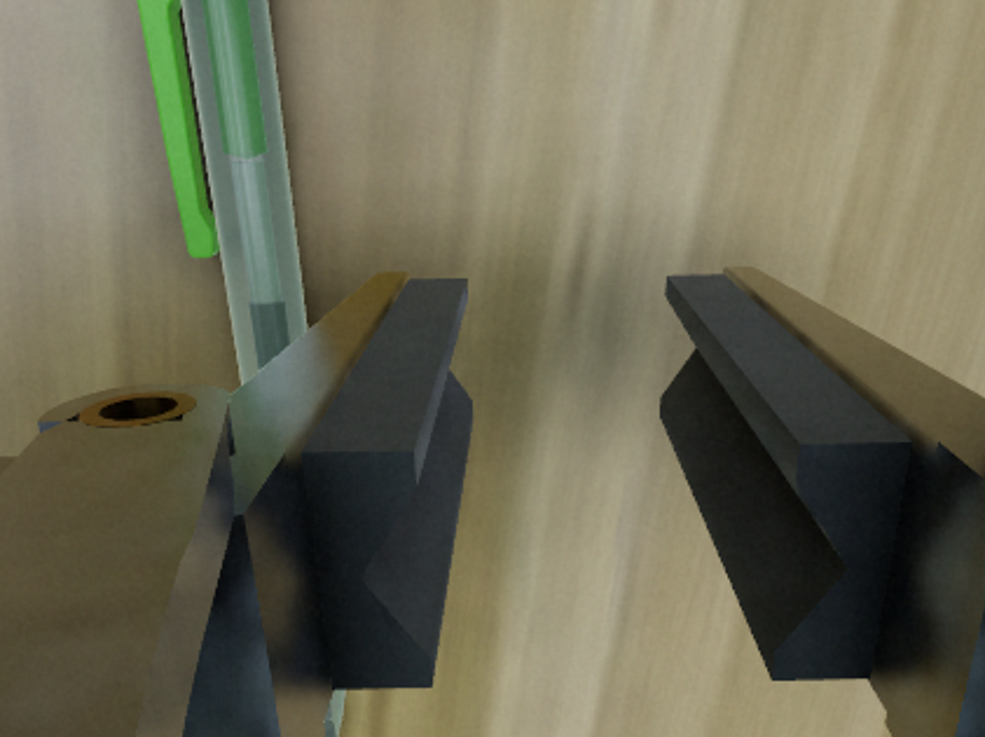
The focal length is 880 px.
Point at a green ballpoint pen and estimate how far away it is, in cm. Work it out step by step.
Pixel: (223, 50)
Edge pixels: (166, 149), (283, 135)
Apparent span = √((283 - 166)² + (149 - 135)²) = 118 px
True span ≈ 1.6 cm
Distance from the camera = focal length × true span / apparent span = 880 × 1.6 / 118 = 11.9 cm
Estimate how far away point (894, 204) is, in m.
0.16
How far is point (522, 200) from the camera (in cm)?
14.1
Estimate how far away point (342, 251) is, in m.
0.14
